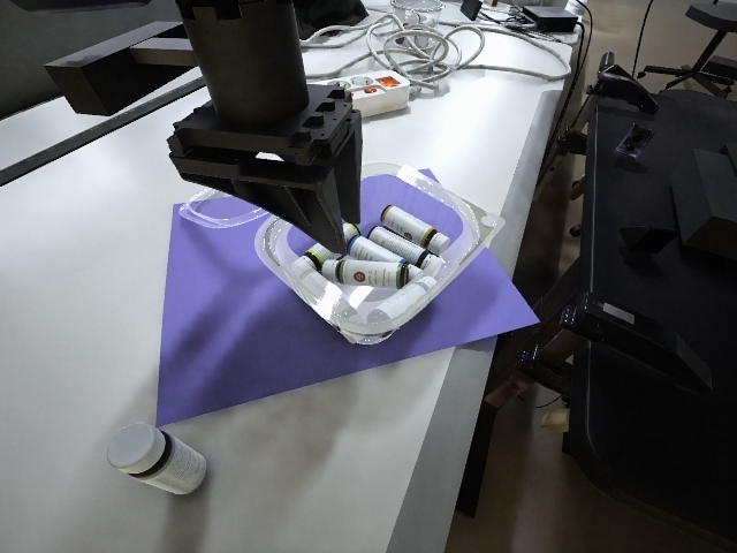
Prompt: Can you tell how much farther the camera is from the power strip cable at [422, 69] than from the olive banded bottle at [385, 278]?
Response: 37.8 centimetres

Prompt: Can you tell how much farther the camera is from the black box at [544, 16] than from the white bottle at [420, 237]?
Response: 54.0 centimetres

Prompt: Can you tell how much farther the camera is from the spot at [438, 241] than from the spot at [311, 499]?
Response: 12.4 centimetres

